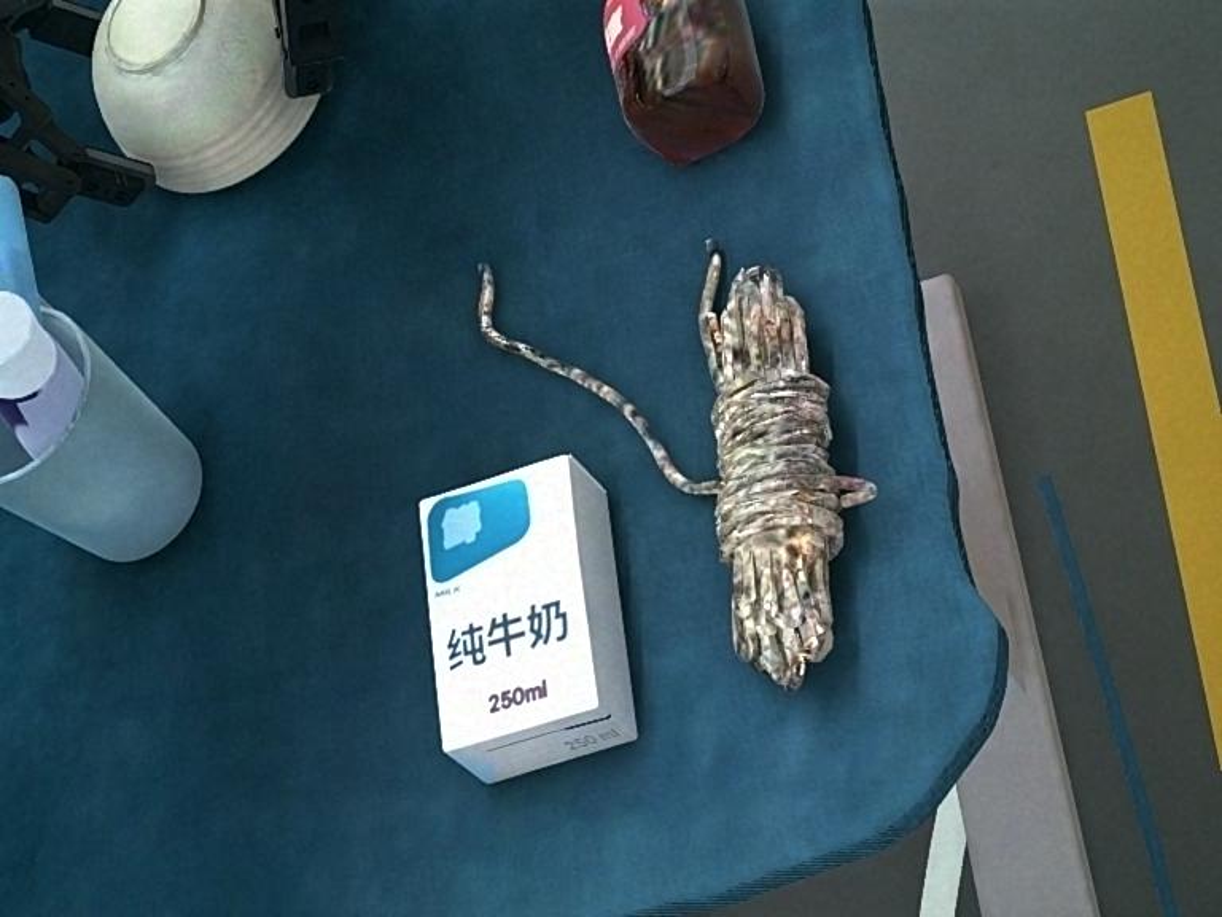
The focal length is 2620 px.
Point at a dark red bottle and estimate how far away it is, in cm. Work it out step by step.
Location: (704, 81)
Edges: (617, 88), (757, 58)
Size in pixels = √((757 − 617)² + (88 − 58)²) = 143 px
True size ≈ 5.9 cm
Depth = focal length × true size / size in pixels = 2620 × 5.9 / 143 = 108.1 cm
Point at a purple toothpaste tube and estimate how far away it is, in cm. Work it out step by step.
Location: (23, 419)
Edges: (16, 437), (70, 359)
Size in pixels = √((70 − 16)² + (437 − 359)²) = 95 px
True size ≈ 3.8 cm
Depth = focal length × true size / size in pixels = 2620 × 3.8 / 95 = 104.8 cm
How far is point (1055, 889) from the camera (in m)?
1.643
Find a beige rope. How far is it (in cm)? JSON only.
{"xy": [772, 392], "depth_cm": 99.4}
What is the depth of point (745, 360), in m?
1.017
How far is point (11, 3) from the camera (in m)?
1.179
